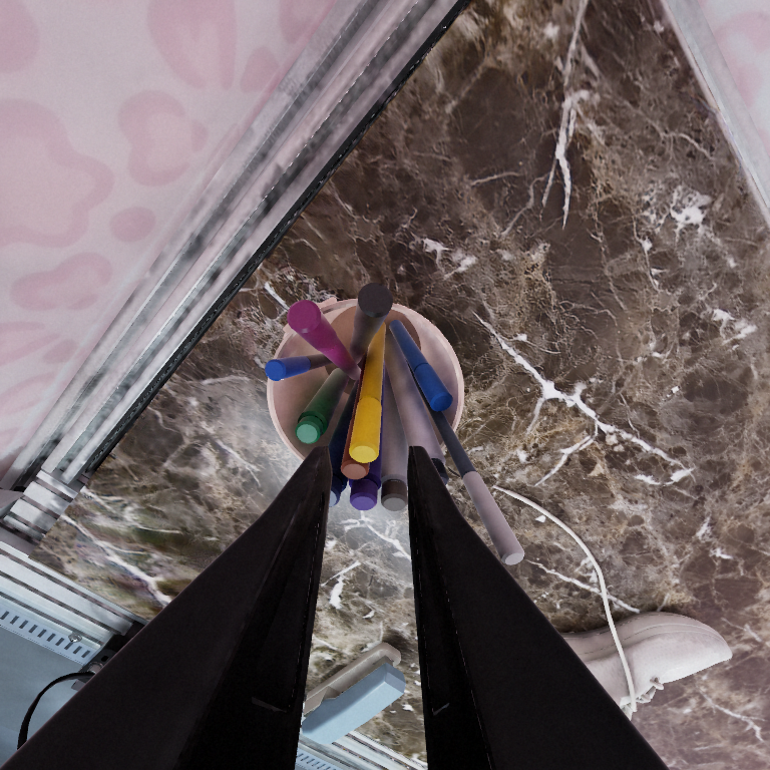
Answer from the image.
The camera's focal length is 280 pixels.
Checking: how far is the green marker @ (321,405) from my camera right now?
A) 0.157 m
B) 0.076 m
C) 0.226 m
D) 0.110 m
A
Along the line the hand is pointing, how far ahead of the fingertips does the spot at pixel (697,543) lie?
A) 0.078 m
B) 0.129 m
A
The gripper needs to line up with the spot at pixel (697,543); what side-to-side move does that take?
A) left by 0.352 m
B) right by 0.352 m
B
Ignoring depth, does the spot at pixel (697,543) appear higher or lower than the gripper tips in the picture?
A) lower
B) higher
A
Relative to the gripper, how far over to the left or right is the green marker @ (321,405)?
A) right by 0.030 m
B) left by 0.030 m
B
